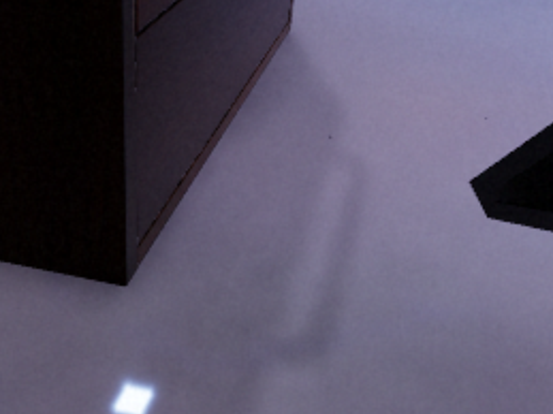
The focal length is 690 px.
> How much farther from the camera is the point at (421, 92) than the point at (368, 395)?
A. 13 centimeters
B. 25 centimeters
B
> What is the true 3D distance from the point at (58, 84) to the point at (408, 173)?
A. 16 centimeters
B. 23 centimeters
C. 11 centimeters
B
> If you measured from the camera, would the point at (408, 173) or the point at (421, 325) be closer?
A. the point at (408, 173)
B. the point at (421, 325)
B
> Please tell me the depth of the point at (517, 387) as seen from the camera.
A. 29 centimeters
B. 21 centimeters
C. 41 centimeters
A
> How far is the point at (58, 84) from me, looking through this camera?
A. 50 centimeters
B. 164 centimeters
C. 91 centimeters
D. 28 centimeters
D
